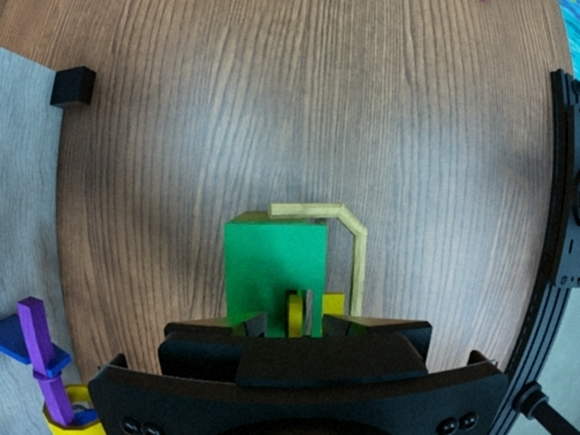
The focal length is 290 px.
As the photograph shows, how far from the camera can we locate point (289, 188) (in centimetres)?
23.4

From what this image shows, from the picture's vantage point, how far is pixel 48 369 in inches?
4.91

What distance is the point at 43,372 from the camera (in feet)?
0.415

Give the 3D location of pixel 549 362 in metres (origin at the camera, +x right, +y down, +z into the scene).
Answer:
(1.502, 0.842, 1.073)

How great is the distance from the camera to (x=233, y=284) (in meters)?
0.166

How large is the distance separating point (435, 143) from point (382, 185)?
0.063m

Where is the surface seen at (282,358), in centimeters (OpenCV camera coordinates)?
(-0.2, 3.3, 6.4)

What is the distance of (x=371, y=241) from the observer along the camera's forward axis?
23.9 cm

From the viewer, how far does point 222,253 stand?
9.43 inches

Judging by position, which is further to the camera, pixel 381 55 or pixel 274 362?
pixel 381 55

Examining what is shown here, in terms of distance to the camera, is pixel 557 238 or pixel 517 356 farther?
pixel 517 356

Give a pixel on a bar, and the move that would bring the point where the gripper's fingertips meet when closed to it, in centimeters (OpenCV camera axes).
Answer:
(37, 317), offset (-16.0, 0.4, -2.4)

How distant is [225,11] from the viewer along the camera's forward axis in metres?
0.217

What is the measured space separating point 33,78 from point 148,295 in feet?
0.764

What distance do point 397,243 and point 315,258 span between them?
0.354 feet

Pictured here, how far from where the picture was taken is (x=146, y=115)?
8.92 inches

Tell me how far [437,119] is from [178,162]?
0.228 m

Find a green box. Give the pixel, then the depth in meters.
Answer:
(277, 267), 0.165 meters

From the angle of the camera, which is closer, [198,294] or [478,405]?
[478,405]
